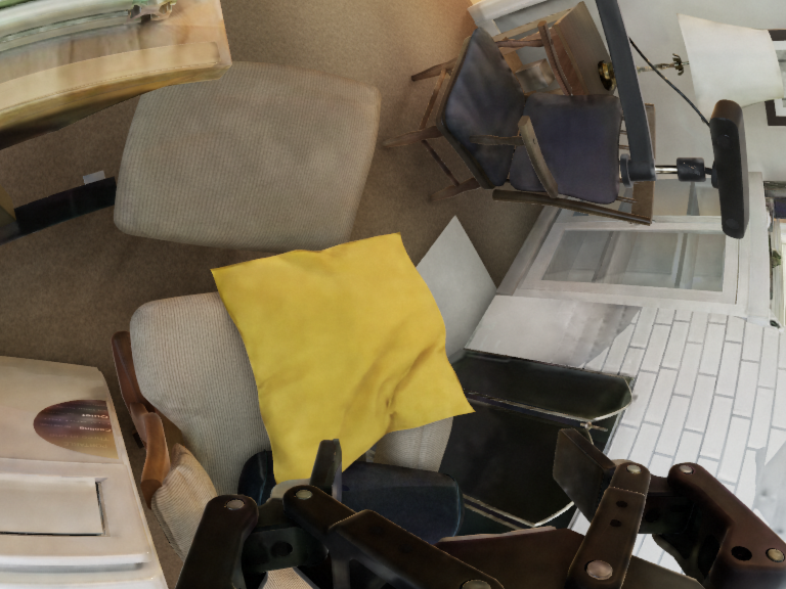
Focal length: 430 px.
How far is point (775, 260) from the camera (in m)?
1.155
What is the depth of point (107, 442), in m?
0.481
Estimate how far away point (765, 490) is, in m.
0.732
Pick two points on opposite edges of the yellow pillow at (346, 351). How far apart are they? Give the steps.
Real span ~ 36.5 cm
Edges: (315, 250), (374, 443)
Span in pixels = sqrt((374 - 315)**2 + (443 - 250)**2) = 202 px
